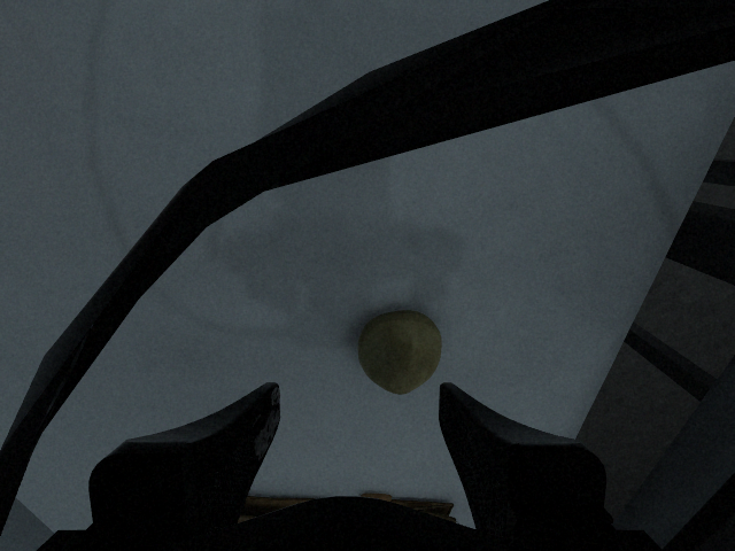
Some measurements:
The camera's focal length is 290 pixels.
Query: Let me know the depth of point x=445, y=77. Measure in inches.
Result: About 0.9 inches from the camera.
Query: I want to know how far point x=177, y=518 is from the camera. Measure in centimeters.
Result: It's 7.3 centimeters away.
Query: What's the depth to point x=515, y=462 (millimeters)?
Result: Around 75 millimeters.
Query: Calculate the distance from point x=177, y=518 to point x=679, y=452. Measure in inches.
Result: Straight line: 13.7 inches.
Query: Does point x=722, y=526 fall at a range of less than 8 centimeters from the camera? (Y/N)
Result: N.
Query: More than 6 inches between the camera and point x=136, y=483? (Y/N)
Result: N.
